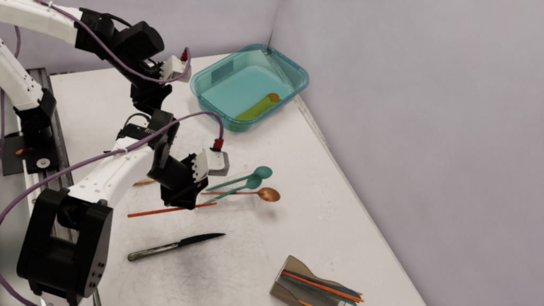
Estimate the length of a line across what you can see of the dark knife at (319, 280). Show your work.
True size ≈ 17.8 cm
Edges: (286, 269), (359, 295)
Size in pixels = √((359 - 286)² + (295 - 269)²) = 77 px
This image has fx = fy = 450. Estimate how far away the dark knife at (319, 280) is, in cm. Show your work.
Depth = focal length × true size / size in pixels = 450 × 17.8 / 77 = 104.0 cm
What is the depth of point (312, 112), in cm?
146.2
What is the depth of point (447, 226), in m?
0.992
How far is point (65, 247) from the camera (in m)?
0.577
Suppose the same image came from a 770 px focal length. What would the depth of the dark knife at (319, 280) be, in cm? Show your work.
Depth = focal length × true size / size in pixels = 770 × 17.8 / 77 = 178.0 cm
